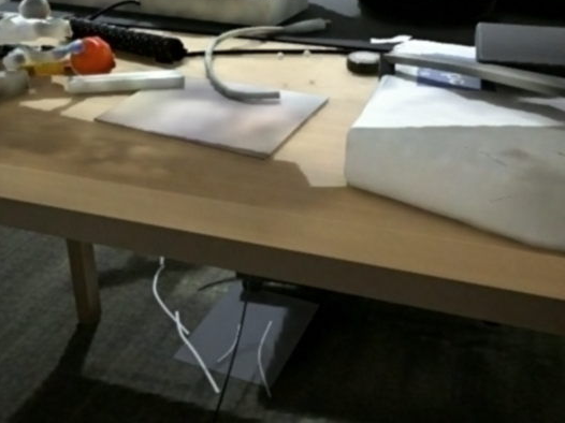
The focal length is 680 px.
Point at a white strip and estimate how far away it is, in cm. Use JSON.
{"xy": [138, 78], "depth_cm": 55.0}
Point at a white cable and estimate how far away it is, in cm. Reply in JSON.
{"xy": [310, 27], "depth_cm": 71.4}
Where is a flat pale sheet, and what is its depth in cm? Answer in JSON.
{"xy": [194, 101], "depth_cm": 52.8}
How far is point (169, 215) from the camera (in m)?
0.402
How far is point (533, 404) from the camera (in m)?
1.258
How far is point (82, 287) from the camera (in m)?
1.407
